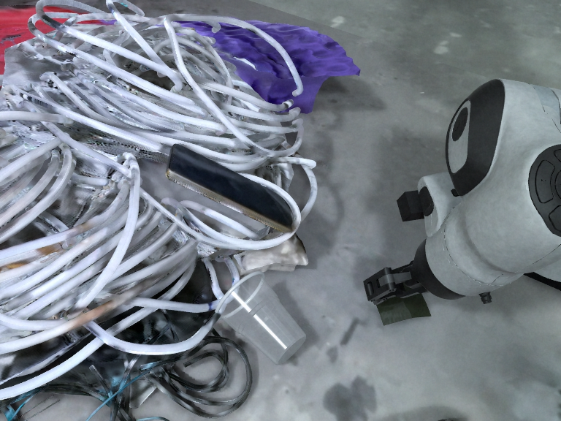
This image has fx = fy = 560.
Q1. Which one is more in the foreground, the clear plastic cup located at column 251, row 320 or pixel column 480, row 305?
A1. clear plastic cup located at column 251, row 320

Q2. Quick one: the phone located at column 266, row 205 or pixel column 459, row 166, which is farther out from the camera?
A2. phone located at column 266, row 205

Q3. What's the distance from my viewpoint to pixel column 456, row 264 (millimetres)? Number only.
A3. 519

